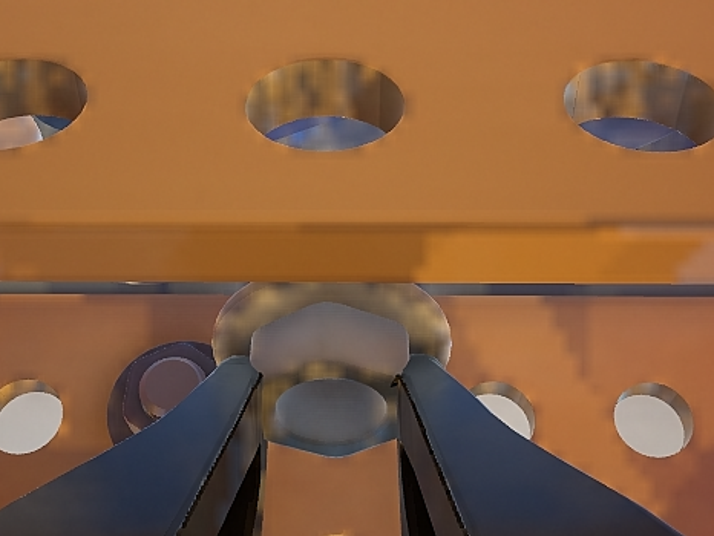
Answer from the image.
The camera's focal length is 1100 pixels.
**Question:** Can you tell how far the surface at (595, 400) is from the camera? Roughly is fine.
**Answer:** roughly 0.24 m

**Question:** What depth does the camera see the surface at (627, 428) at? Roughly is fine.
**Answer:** roughly 0.34 m

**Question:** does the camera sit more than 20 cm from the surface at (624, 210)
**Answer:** no

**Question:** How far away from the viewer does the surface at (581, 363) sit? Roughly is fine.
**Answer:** roughly 0.25 m

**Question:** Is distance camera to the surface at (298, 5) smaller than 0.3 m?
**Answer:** yes

